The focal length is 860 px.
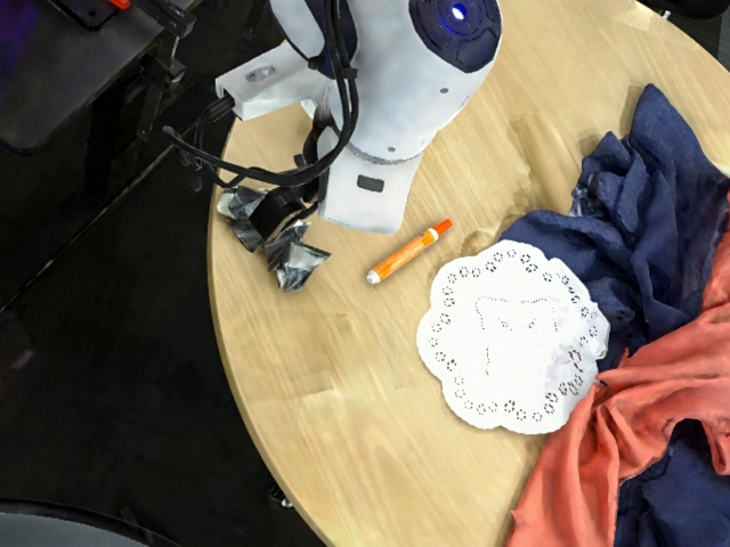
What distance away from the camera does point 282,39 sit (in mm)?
1897

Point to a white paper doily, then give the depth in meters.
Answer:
(520, 362), 1.001 meters

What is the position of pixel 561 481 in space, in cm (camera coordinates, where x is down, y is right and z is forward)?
(23.2, 21.9, 96.2)

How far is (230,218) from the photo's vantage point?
0.95 metres

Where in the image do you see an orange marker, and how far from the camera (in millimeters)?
(427, 235), 1009 millimeters

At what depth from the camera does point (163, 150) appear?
5.339 feet

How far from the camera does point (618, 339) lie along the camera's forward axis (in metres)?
1.08

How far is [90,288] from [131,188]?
0.22 metres

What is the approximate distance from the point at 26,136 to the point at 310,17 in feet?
1.17

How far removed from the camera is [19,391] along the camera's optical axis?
4.875 ft

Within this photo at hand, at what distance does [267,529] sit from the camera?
1.56 m

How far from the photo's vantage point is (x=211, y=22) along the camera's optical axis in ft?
6.06

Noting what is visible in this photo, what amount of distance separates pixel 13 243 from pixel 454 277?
924mm

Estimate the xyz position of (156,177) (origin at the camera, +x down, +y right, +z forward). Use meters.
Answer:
(-0.190, -0.411, 1.695)

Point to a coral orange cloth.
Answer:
[632,414]

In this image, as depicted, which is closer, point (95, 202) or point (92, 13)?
point (92, 13)

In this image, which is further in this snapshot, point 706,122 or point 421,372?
point 706,122

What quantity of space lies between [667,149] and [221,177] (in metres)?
0.61

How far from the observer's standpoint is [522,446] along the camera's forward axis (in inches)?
38.91

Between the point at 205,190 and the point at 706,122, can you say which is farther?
the point at 205,190
